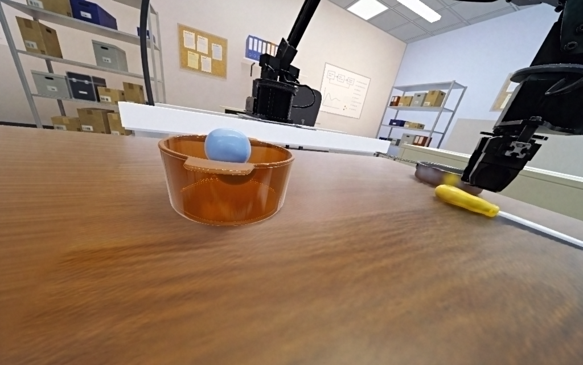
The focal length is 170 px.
distance between pixel 269,221 and the bowl located at 254,189:
3cm.
the knife located at 466,201/the bowl located at 254,189 closer to camera:
The bowl.
pixel 225,283 camera range:
7cm.
distance from camera to pixel 366,280:
8cm.
pixel 416,167 observed depth:
30cm.
pixel 269,221 camera distance:
11cm.
distance camera to pixel 70,153:
16cm.
